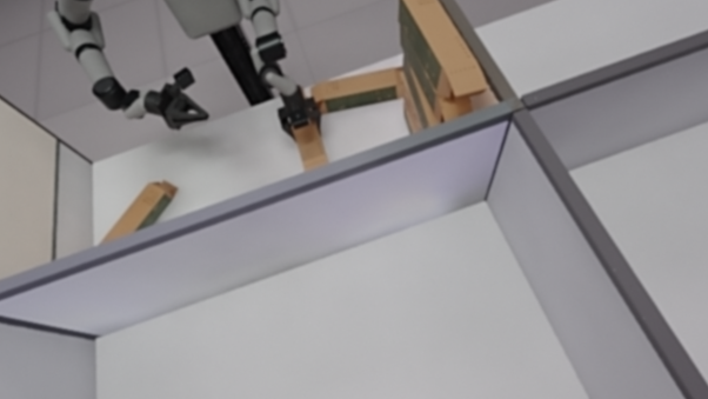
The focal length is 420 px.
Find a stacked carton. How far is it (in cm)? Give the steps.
Location: (438, 37)
Edges: (416, 55), (458, 33)
Size in the image = sqrt((458 - 416)^2 + (55 - 33)^2) = 47 px
True size ≈ 8.9 cm
Distance from the camera = focal length * true size / size in the image = 420 * 8.9 / 47 = 79.5 cm
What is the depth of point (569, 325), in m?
0.77
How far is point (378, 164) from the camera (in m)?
0.71
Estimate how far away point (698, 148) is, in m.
0.98
